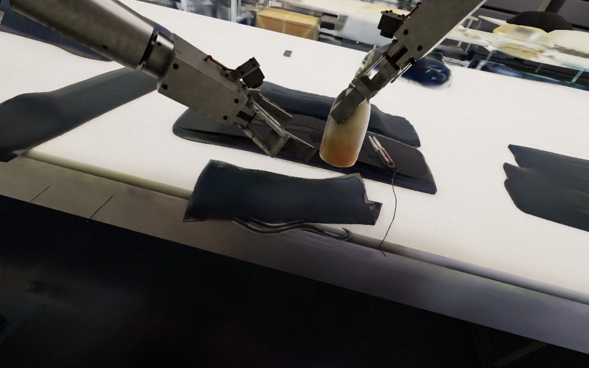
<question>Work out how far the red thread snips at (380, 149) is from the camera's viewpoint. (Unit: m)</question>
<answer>0.568 m</answer>
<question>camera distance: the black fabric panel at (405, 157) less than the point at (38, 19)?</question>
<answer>No</answer>
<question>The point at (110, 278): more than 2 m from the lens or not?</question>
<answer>No</answer>
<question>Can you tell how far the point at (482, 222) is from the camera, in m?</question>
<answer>0.510 m</answer>
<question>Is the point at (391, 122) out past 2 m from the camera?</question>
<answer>No</answer>
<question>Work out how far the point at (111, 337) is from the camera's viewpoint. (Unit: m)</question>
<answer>0.901 m</answer>
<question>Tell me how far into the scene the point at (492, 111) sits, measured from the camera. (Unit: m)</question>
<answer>1.025 m</answer>
